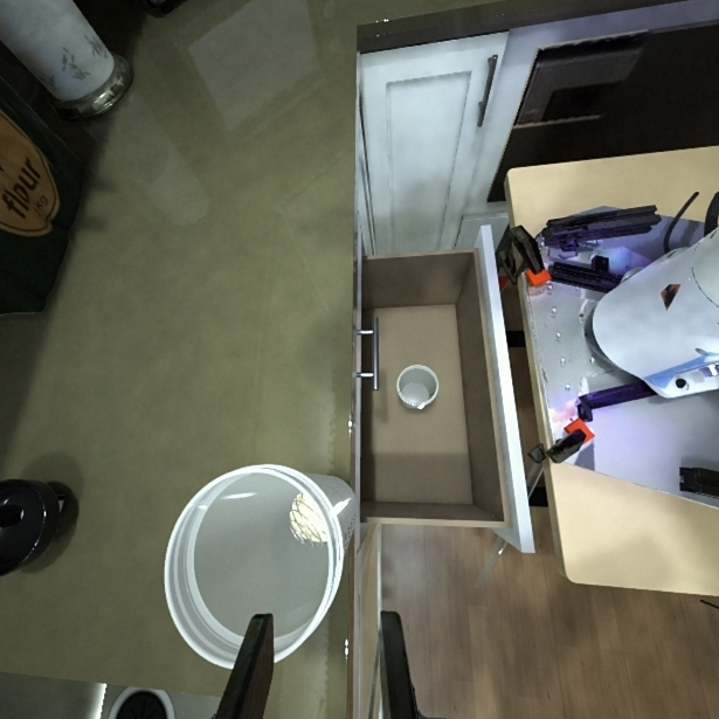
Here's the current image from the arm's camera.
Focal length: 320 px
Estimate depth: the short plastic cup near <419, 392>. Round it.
33 in.
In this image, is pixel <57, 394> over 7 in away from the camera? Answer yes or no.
Yes.
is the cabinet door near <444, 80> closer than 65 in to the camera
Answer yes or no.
Yes.
